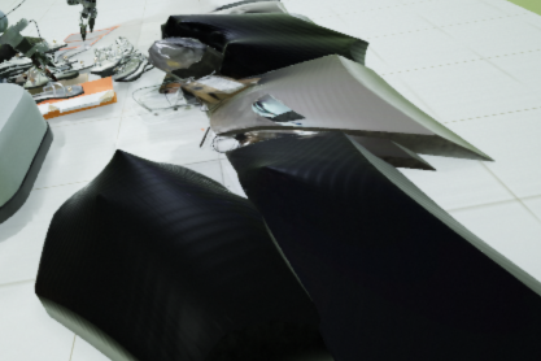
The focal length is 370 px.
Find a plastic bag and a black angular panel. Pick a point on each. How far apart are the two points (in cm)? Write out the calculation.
Plastic bag: pixel (201, 64), depth ≈ 162.0 cm
Black angular panel: pixel (139, 243), depth ≈ 88.4 cm
Difference across the image ≈ 71.1 cm
Depth difference = 162.0 − 88.4 = 73.6 cm
Distance = √(difference across the image² + depth difference²) = √(71.1² + 73.6²) = 102.3 cm
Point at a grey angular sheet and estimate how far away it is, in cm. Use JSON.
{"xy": [339, 107], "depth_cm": 126.6}
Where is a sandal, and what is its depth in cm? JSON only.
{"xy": [4, 65], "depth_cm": 181.4}
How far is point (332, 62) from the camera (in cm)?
150.9
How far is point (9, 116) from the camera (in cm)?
115.6
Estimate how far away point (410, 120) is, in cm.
117.4
